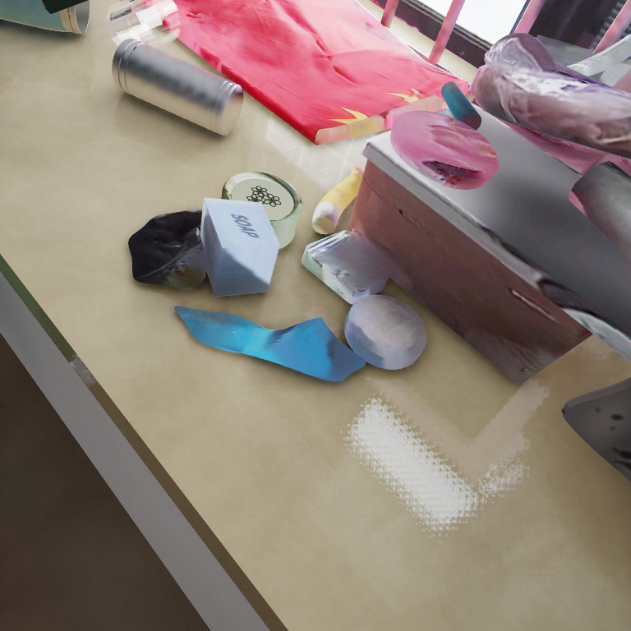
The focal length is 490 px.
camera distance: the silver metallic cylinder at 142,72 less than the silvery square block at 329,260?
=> No
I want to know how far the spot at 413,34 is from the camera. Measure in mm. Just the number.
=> 1059
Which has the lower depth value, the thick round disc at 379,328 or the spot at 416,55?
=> thick round disc at 379,328
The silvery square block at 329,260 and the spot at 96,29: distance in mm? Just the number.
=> 547
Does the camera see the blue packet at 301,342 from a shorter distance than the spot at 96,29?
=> Yes
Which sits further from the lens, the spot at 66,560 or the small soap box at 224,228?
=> spot at 66,560
